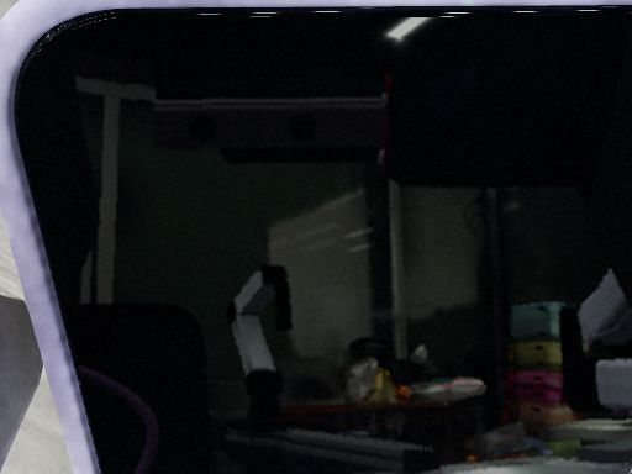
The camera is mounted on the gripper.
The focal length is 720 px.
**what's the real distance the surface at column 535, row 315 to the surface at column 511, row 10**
~3.4 cm

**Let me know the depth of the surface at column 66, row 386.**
~8.4 cm

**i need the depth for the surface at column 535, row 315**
~7.9 cm

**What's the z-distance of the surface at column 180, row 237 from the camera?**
~7.4 cm

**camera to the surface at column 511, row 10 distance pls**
~6.1 cm

